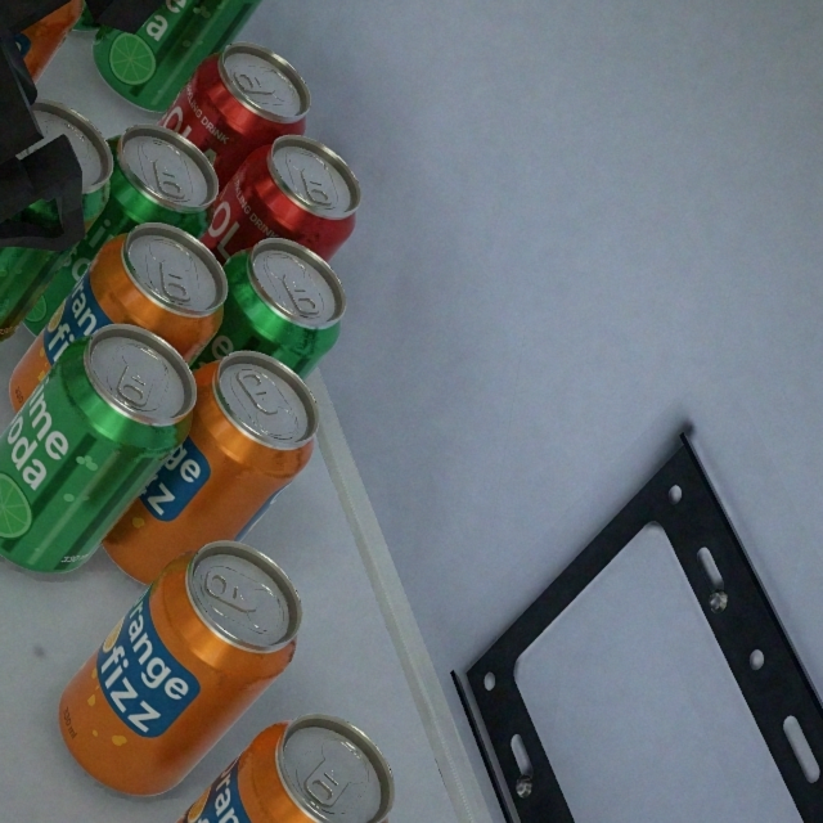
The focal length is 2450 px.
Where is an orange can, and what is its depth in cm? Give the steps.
Position in the image: (108, 711)
Endpoints: (84, 770), (276, 563)
Apparent span = √((276 − 84)² + (770 − 563)²) = 282 px
Physical span ≈ 12.2 cm
Depth = focal length × physical span ÷ apparent span = 2450 × 12.2 ÷ 282 = 106.0 cm
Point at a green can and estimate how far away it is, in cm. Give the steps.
Position in the image: (109, 377)
Endpoints: (4, 558), (164, 340)
Apparent span = √((164 − 4)² + (558 − 340)²) = 270 px
Physical span ≈ 12.2 cm
Depth = focal length × physical span ÷ apparent span = 2450 × 12.2 ÷ 270 = 110.7 cm
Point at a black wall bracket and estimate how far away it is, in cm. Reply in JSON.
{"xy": [705, 520], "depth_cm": 112.9}
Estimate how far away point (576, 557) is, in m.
1.195
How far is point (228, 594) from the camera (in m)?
1.009
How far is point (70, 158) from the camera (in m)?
1.020
